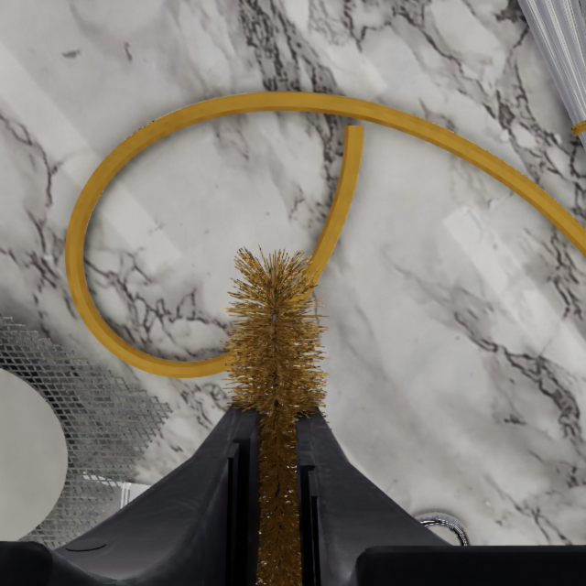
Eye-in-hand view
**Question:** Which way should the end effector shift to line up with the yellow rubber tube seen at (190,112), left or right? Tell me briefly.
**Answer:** Relative to my fingers, the yellow rubber tube seen at (190,112) is on my left.

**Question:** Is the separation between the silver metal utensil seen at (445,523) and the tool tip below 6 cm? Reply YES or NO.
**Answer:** NO

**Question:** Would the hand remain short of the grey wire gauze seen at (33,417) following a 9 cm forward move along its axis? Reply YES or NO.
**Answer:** NO

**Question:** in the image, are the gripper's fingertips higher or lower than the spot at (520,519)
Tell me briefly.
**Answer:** The gripper's fingertips are higher in the image.

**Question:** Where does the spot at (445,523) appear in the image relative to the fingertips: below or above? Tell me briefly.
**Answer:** In the image, the spot at (445,523) is below the fingertips.

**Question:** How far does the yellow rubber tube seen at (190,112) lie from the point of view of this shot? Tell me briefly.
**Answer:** The yellow rubber tube seen at (190,112) has a depth from the camera of 21.8 cm.

